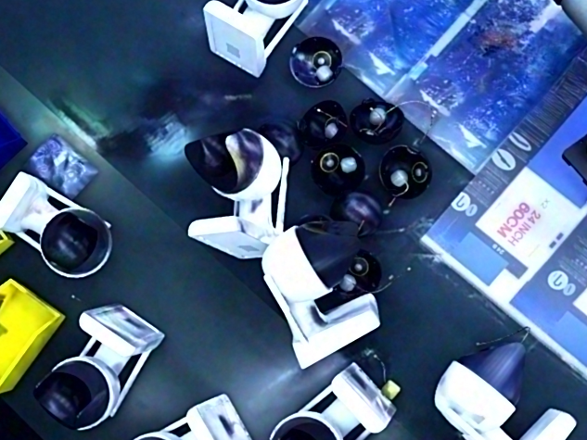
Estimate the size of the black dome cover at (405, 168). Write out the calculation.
Physical span ≈ 9.2 cm
Edge pixels: (405, 144), (405, 199)
Apparent span = 199 - 144 = 55 px
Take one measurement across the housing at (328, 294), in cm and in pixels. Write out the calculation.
Physical span ≈ 19.3 cm
Edge pixels: (300, 225), (348, 342)
Apparent span = √((348 - 300)² + (342 - 225)²) = 126 px
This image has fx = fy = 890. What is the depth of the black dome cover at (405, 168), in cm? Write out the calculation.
Depth = focal length × physical span / apparent span = 890 × 9.2 / 55 = 148.9 cm
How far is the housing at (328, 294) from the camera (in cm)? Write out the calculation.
Depth = focal length × physical span / apparent span = 890 × 19.3 / 126 = 136.3 cm
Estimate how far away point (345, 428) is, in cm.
140.1
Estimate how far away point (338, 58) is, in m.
1.51
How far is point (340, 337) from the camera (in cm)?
135.6
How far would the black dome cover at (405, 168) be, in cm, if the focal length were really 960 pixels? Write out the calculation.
Depth = focal length × physical span / apparent span = 960 × 9.2 / 55 = 160.6 cm
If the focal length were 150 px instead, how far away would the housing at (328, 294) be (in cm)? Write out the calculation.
Depth = focal length × physical span / apparent span = 150 × 19.3 / 126 = 23.0 cm
